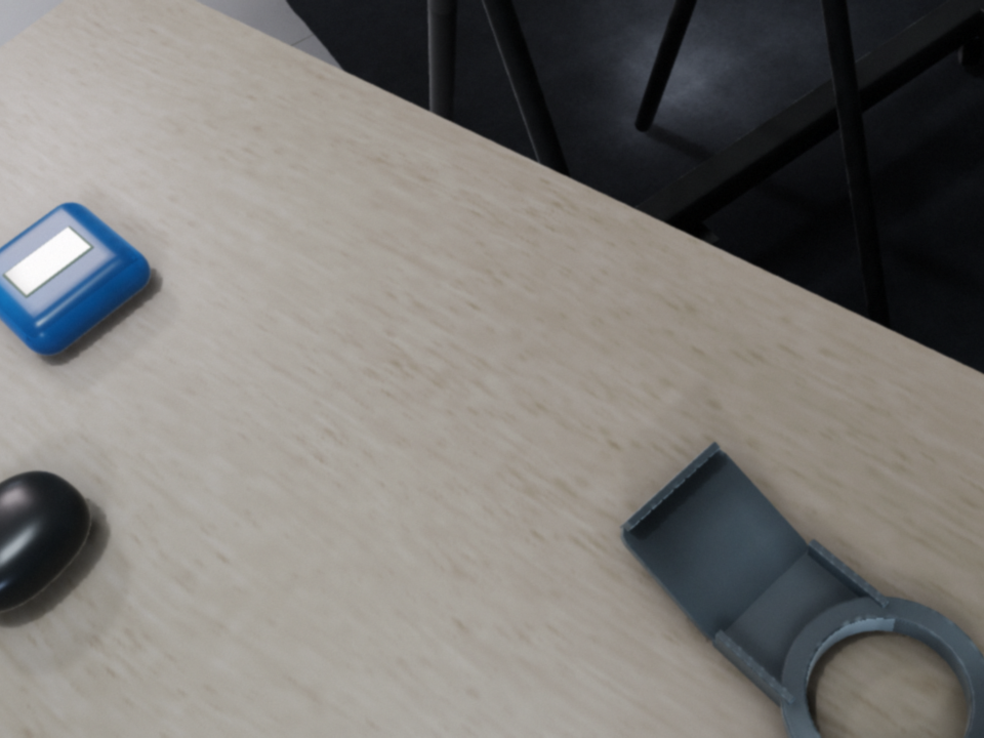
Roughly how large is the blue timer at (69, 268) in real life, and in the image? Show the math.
Physical span ≈ 6.1 cm
Edge pixels: (2, 321), (116, 232)
Span in the image = √((116 − 2)² + (321 − 232)²) = 145 px
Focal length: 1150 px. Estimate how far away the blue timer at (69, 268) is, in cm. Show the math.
Depth = focal length × physical span ÷ span in the image = 1150 × 6.1 ÷ 145 = 48.4 cm
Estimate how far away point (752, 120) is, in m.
1.586
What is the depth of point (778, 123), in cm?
139.2
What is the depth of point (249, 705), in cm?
39.6
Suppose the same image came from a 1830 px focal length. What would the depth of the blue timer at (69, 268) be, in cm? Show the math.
Depth = focal length × physical span ÷ span in the image = 1830 × 6.1 ÷ 145 = 77.0 cm
